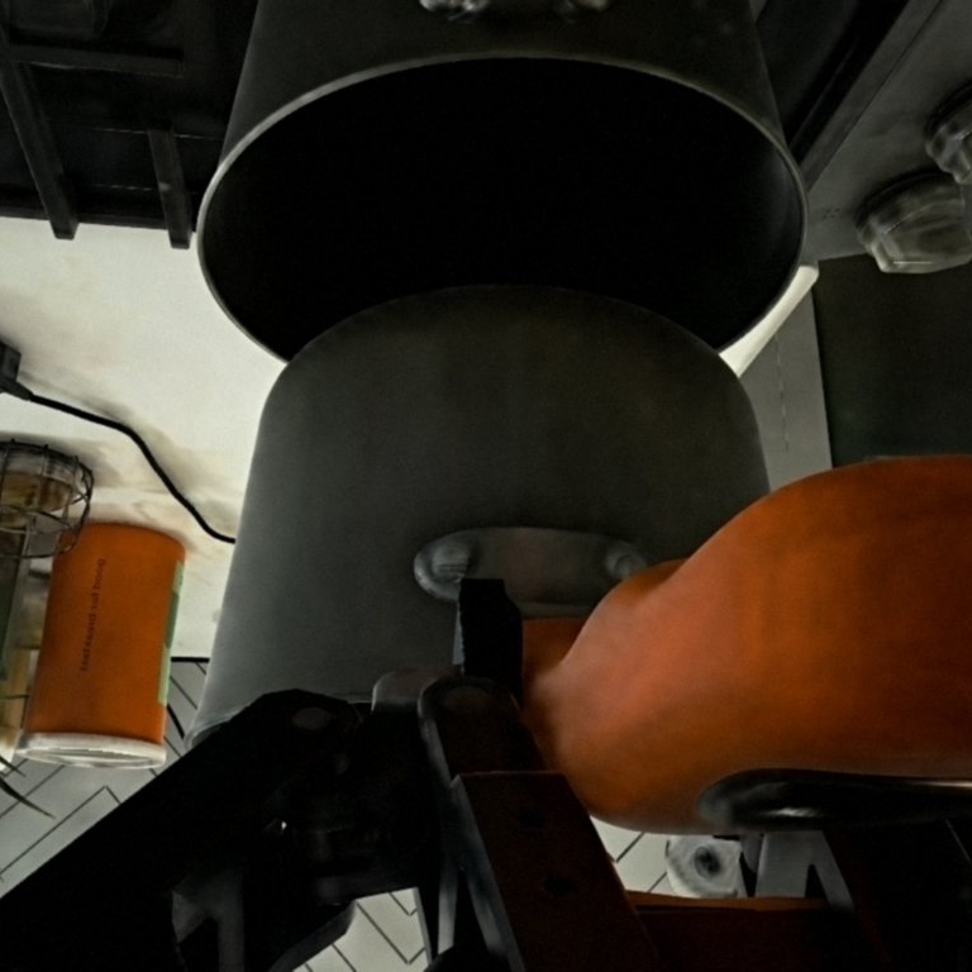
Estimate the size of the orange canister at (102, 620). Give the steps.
Real size ≈ 25.1 cm
Edge pixels: (88, 766), (113, 522)
Size in pixels = √((113 - 88)² + (766 - 522)²) = 245 px
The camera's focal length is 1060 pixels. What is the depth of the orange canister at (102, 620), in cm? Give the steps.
Distance from the camera = focal length × real size / size in pixels = 1060 × 25.1 / 245 = 108.6 cm
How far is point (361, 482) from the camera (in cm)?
24.8
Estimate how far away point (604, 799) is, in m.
0.088
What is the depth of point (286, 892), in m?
0.126
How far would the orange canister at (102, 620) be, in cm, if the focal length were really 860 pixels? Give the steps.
Distance from the camera = focal length × real size / size in pixels = 860 × 25.1 / 245 = 88.1 cm
